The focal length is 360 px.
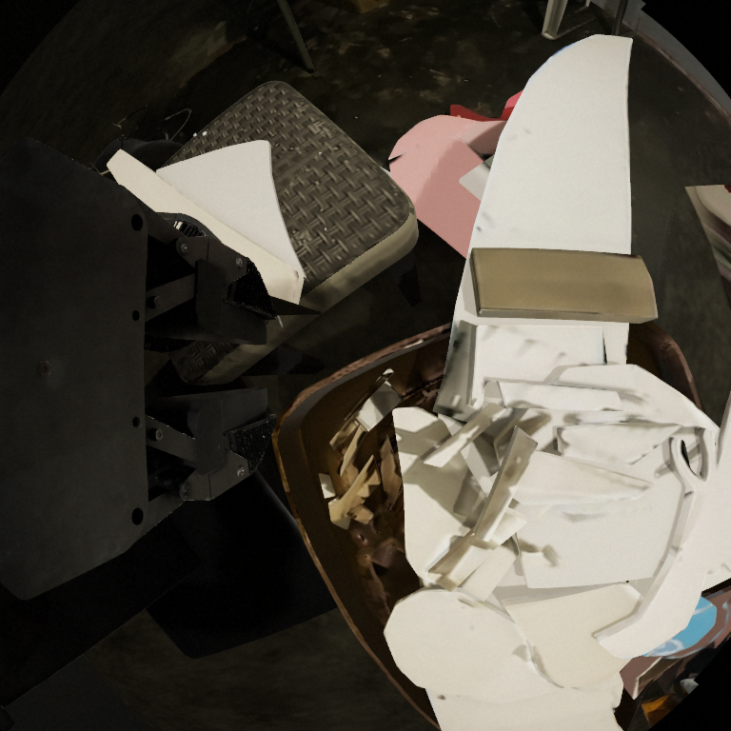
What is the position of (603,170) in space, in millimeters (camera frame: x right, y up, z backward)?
(249, 203, -273)

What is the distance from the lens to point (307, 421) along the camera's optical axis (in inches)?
16.15

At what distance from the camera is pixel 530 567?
25.2 cm

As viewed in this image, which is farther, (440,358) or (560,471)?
(440,358)

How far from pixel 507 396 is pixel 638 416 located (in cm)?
12.9

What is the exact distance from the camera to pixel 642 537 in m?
0.233

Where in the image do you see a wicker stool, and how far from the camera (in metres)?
(340, 252), 0.328 metres

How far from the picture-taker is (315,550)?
345 mm

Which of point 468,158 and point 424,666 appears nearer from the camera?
point 424,666

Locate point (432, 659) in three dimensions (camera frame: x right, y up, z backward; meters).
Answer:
(0.069, -0.300, -0.272)

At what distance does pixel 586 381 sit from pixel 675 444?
0.104m

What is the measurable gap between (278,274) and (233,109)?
270 mm

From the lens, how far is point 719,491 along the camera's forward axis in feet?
0.672

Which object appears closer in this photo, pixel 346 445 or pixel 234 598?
pixel 346 445

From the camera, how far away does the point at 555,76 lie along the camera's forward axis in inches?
11.18

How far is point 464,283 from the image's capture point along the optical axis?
0.985ft

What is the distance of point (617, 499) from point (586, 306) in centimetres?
16.1

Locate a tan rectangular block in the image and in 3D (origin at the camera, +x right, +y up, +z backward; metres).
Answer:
(557, 275), at (0.156, 0.073, -0.254)

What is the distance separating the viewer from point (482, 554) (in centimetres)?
26.4
